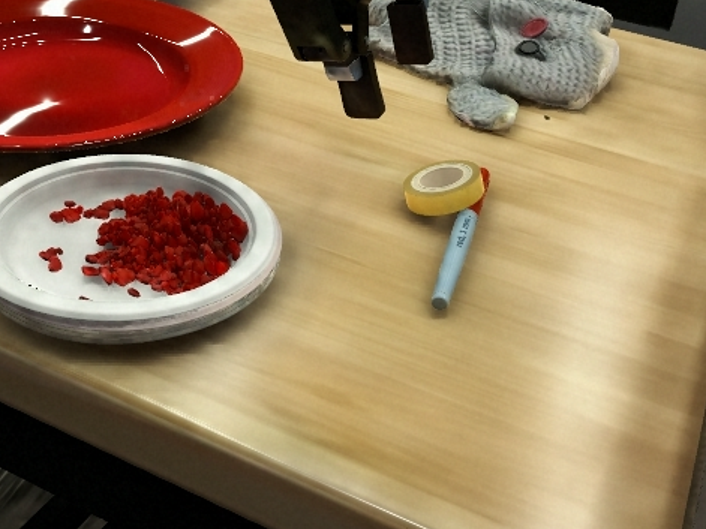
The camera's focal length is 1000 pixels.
Q: The point at (585, 400) or the red plate located at (2, 59), which one's closer?
Options: the red plate located at (2, 59) | the point at (585, 400)
A: the point at (585, 400)
Q: Let me know the depth of the white plate located at (8, 249).
Options: 28 cm | 50 cm
A: 50 cm
Q: I'd like to know which is nearer the camera: the point at (610, 261) or the point at (424, 414).
Options: the point at (424, 414) | the point at (610, 261)
A: the point at (424, 414)
Q: Tell me if the point at (56, 42) is farther away than the point at (321, 447).
Options: No | Yes
A: Yes
Q: The point at (242, 132) vs the point at (459, 29): is the first one nearer the camera?
Options: Yes | No
A: Yes
Q: How far off is the point at (242, 132) from the point at (56, 42)?
Options: 6 cm | 3 cm | 11 cm | 19 cm
A: 19 cm
